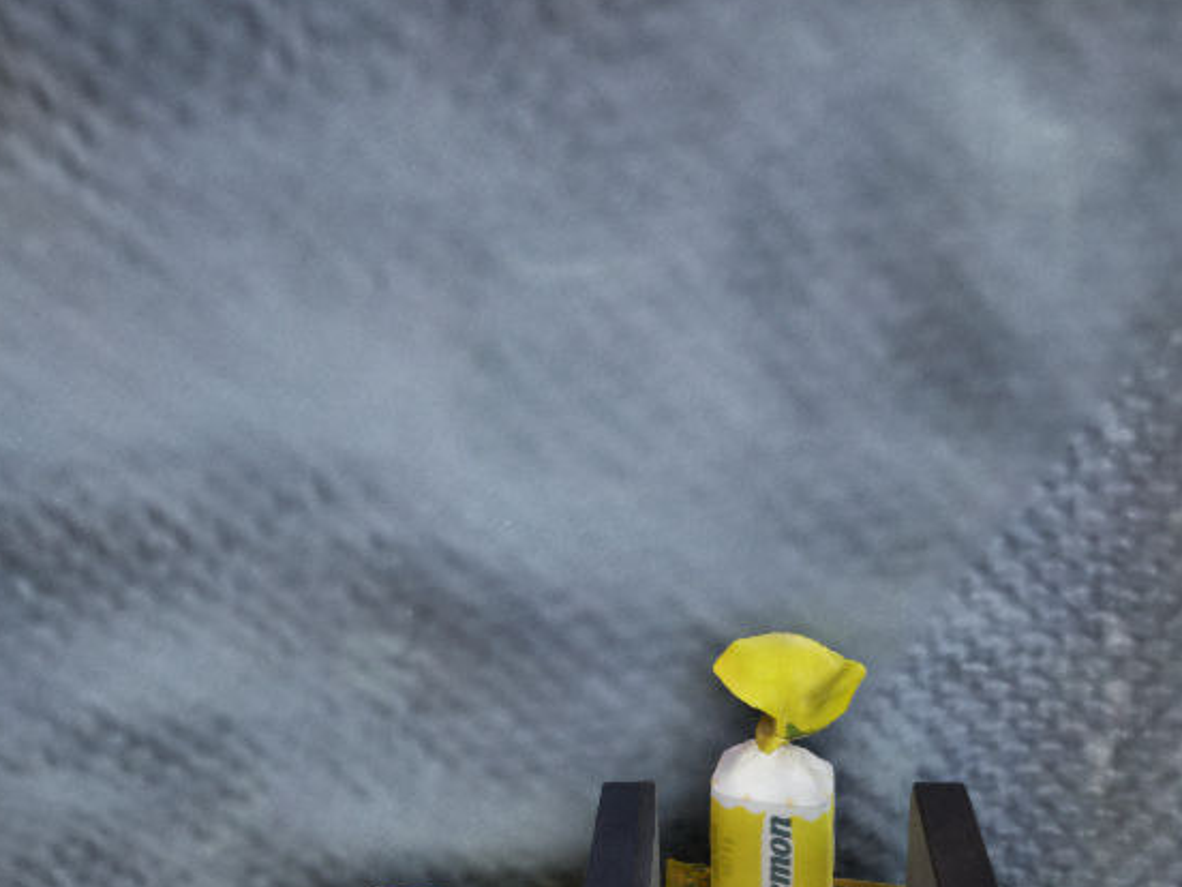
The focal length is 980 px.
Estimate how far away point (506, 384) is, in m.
0.122
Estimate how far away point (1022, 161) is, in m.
0.113
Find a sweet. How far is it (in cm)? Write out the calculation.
Location: (756, 879)
Edge pixels: (711, 820), (832, 826)
Apparent size = sqrt((832 - 711)^2 + (826 - 820)^2) = 121 px
Physical size ≈ 1.6 cm
Distance = focal length * physical size / apparent size = 980 * 1.6 / 121 = 13.0 cm
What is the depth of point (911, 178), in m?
0.114
